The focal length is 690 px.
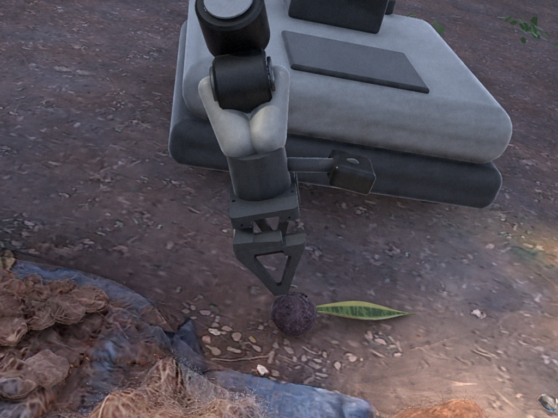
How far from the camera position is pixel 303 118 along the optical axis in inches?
36.23

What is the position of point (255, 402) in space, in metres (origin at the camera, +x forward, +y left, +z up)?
(0.617, 0.021, -0.174)

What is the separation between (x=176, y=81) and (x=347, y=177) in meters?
0.50

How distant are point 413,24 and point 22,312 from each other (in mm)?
899

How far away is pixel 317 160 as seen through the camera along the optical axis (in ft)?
2.17

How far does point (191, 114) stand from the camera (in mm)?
937

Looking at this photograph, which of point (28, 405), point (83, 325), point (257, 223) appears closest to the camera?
point (28, 405)

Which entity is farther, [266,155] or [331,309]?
[331,309]

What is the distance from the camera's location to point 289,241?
25.17 inches

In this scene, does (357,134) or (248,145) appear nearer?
(248,145)

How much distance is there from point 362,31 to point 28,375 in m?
0.79

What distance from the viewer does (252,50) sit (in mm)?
641

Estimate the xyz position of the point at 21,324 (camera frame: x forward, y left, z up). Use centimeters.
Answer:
(65.3, 24.5, -11.0)

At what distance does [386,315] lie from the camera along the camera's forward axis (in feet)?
2.74

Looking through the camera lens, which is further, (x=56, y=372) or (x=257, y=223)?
(x=257, y=223)

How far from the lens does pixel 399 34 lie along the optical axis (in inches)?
46.80

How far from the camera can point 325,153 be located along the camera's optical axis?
3.113ft

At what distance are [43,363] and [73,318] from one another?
0.07 meters

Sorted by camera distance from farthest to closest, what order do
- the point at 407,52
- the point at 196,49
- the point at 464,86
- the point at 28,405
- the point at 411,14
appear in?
the point at 411,14, the point at 407,52, the point at 464,86, the point at 196,49, the point at 28,405

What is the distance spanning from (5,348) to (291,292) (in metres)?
0.30

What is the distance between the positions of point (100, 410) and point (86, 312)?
0.18 meters

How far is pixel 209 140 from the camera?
0.92 metres

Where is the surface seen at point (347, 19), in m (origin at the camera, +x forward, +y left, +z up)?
(1.137, -0.113, 0.313)
